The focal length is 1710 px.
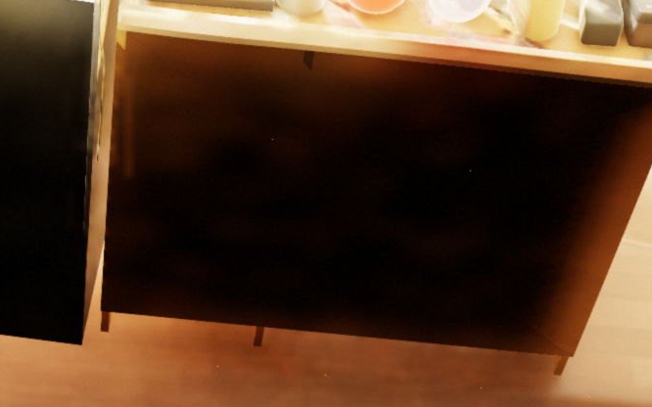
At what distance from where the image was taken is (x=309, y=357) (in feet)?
10.415

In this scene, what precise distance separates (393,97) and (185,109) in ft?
1.064

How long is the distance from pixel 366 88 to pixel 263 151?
21.7 centimetres

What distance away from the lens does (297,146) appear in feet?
8.952

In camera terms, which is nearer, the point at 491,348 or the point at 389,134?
the point at 389,134

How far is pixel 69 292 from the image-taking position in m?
3.014

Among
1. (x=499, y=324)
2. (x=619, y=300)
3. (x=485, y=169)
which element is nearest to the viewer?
(x=485, y=169)

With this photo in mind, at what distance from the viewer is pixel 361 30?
254.6 centimetres

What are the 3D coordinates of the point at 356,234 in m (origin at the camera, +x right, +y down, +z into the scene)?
(0.052, 0.052, 2.889)

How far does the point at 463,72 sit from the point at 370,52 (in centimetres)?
14.9

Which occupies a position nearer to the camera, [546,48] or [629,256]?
[546,48]

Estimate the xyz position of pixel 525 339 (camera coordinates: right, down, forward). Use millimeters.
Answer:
(361, 247, 3102)

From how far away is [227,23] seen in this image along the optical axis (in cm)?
252.1

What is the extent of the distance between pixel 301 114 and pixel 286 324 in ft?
1.774

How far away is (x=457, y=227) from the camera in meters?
2.871

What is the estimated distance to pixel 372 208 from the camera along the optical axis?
2839 mm

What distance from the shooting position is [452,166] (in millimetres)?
2758

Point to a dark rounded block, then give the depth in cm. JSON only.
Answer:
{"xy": [594, 20], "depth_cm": 260.1}
